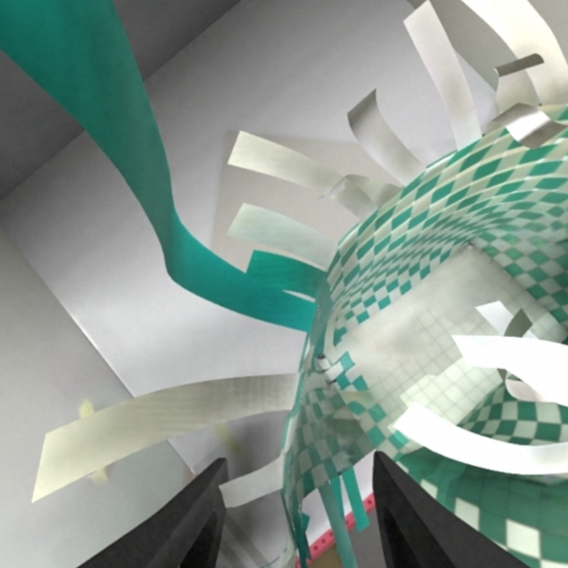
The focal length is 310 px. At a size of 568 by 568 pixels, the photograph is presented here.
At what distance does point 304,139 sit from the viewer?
0.337 meters

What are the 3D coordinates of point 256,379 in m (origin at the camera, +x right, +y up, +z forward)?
(-0.009, -0.034, 0.107)

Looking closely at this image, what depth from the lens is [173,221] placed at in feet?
0.223

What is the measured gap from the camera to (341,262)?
152mm

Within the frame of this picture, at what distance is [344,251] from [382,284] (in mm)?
147

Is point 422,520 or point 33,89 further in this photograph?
point 33,89

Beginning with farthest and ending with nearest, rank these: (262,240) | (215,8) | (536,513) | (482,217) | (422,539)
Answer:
(215,8)
(482,217)
(536,513)
(262,240)
(422,539)

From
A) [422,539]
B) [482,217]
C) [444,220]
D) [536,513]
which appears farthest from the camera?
[482,217]

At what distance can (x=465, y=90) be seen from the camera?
0.125 metres

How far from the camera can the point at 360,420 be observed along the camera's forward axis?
0.879 ft

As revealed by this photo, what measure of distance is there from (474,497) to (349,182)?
198 mm

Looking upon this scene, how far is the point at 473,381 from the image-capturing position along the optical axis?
0.281 meters

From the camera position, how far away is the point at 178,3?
325mm

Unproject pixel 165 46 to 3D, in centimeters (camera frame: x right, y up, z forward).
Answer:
(-12.3, 24.8, 34.8)

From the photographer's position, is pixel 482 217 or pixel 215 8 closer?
pixel 482 217

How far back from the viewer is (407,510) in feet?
0.214

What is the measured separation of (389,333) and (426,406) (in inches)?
2.94

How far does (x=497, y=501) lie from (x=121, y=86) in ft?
0.788

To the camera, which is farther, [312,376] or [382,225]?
[312,376]

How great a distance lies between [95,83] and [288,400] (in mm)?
103

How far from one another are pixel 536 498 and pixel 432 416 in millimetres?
111

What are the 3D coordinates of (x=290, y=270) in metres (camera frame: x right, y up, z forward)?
(0.003, 0.004, 0.118)

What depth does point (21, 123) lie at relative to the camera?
31.4 centimetres
